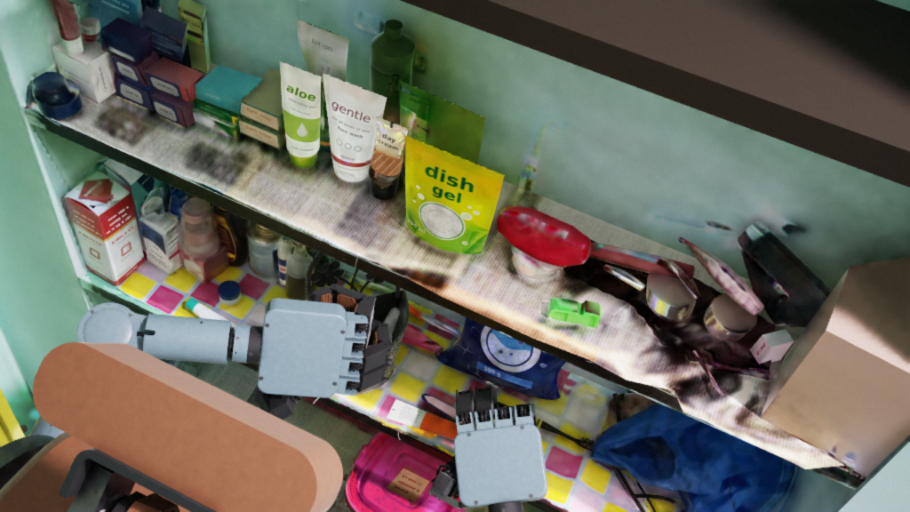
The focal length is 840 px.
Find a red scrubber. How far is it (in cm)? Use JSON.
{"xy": [538, 234], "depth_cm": 92.1}
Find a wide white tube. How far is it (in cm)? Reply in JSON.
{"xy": [361, 121], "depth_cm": 95.9}
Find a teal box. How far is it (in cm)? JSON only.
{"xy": [237, 84], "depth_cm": 103.5}
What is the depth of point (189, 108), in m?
1.047
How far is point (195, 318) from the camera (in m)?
0.919
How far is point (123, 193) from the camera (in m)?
1.167
